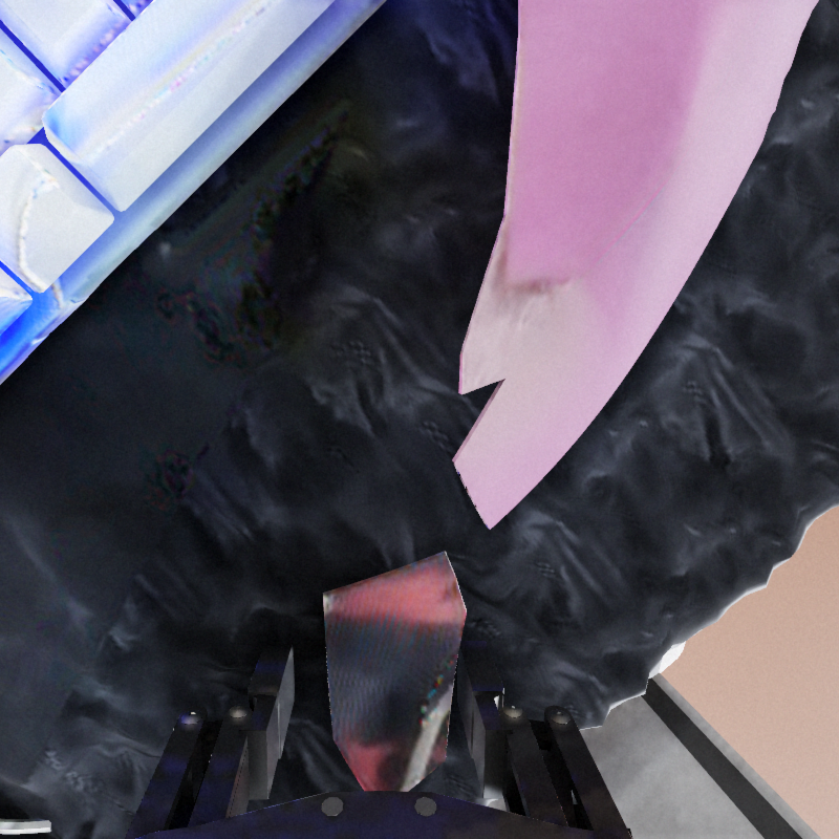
> Which side of the fingers is the spot at pixel x=578, y=639 on, and how far over?
A. 5.8 centimeters left B. 5.8 centimeters right
B
> how to center the jaws on the spot at pixel x=716, y=331? left or right, up or down, how much
A. 9.3 centimeters left and 9.2 centimeters up B. 9.3 centimeters right and 9.2 centimeters up C. 9.3 centimeters right and 9.2 centimeters down D. 9.3 centimeters left and 9.2 centimeters down
B
> vertical offset of the spot at pixel x=578, y=639 from the tool axis in the gripper's frame? (in centimeters)
0.5 centimeters up
> How far is the fingertip position from the spot at pixel x=400, y=8?
A. 16.6 centimeters B. 28.3 centimeters
A
> How much does the wrist need to advance for the fingertips to be even with the spot at pixel x=716, y=331? (in centimeters)
1.9 centimeters
